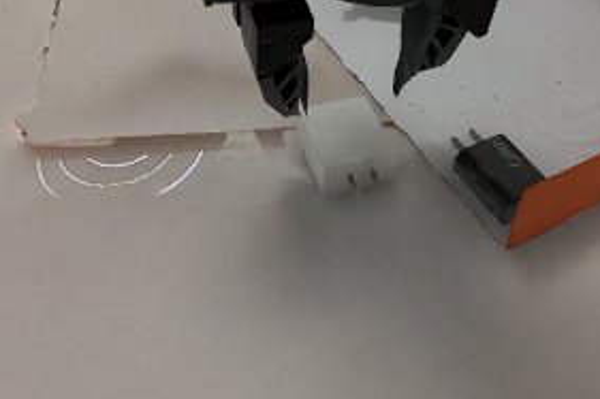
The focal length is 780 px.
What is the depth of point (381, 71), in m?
0.489
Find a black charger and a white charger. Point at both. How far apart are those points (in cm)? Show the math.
Black charger: pixel (498, 182), depth ≈ 40.3 cm
White charger: pixel (329, 129), depth ≈ 41.9 cm
Offset in the image plane ≈ 9.3 cm
Depth offset = 41.9 − 40.3 = 1.6 cm
Distance = √(offset in the image plane² + depth offset²) = √(9.3² + 1.6²) = 9.4 cm
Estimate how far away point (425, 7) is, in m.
0.373
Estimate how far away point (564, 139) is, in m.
0.462
